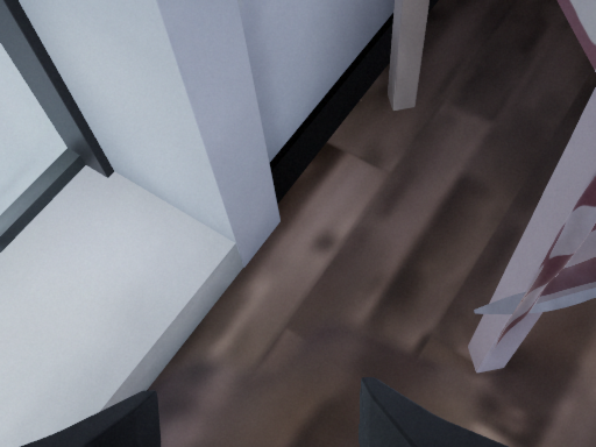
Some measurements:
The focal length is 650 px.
Which direction, up or down in its own view, must the hand go to point right at the spot at (584, 0)?
Up
The spot at (584, 0) — how far ahead of the fingertips along the approach axis?
About 29.2 cm
Is the gripper going to be short of the red-white checkered tablecloth @ (559, 267) even after moving 20 cm in the direction it points?
Yes
How far do the fingertips need to slide left or right to match up with the red-white checkered tablecloth @ (559, 267)?
20.7 cm right
